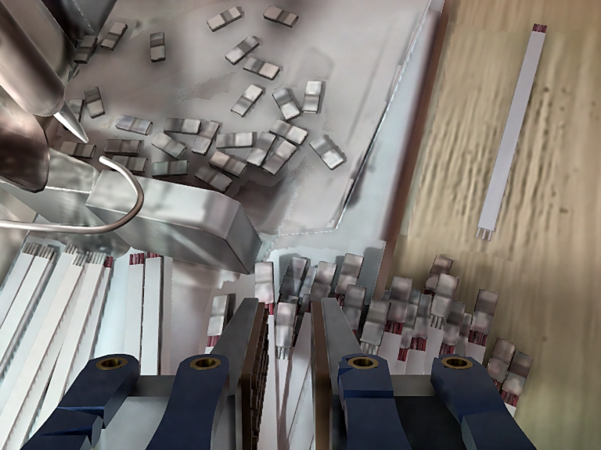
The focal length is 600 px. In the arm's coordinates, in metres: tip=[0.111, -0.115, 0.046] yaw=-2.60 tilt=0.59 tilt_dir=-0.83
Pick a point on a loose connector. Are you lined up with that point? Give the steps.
Loose connector: at (109, 39)
Going straight down, the gripper lands at: (302, 354)
Offset right in the image: about -0.091 m
Offset up in the image: about 0.150 m
Image right, in the arm's axes = (cos(yaw), sin(yaw)) = (cos(-2.60), sin(-2.60)) = (-0.857, -0.516)
Image up, in the arm's axes = (-sin(yaw), cos(yaw)) = (0.516, -0.857)
Move = offset right * image right + offset up * image up = -0.091 * (-0.857, -0.516) + 0.150 * (0.516, -0.857) = (0.155, -0.082) m
Goal = tip + move = (0.111, -0.115) + (0.155, -0.082) = (0.266, -0.197) m
Distance to move = sqrt(0.155^2 + (-0.082)^2) = 0.175 m
Lined up (within 0.02 m)? 0.175 >= 0.02, so no
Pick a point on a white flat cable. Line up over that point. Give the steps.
White flat cable: at (135, 325)
Going straight down, the gripper lands at: (302, 354)
Offset right in the image: about -0.063 m
Offset up in the image: about 0.015 m
Image right, in the arm's axes = (cos(yaw), sin(yaw)) = (cos(-2.60), sin(-2.60)) = (-0.857, -0.516)
Image up, in the arm's axes = (-sin(yaw), cos(yaw)) = (0.516, -0.857)
Move = offset right * image right + offset up * image up = -0.063 * (-0.857, -0.516) + 0.015 * (0.516, -0.857) = (0.062, 0.020) m
Goal = tip + move = (0.111, -0.115) + (0.062, 0.020) = (0.173, -0.095) m
Distance to move = sqrt(0.062^2 + 0.020^2) = 0.065 m
Lined up before the move (within 0.02 m)? 0.065 >= 0.02, so no
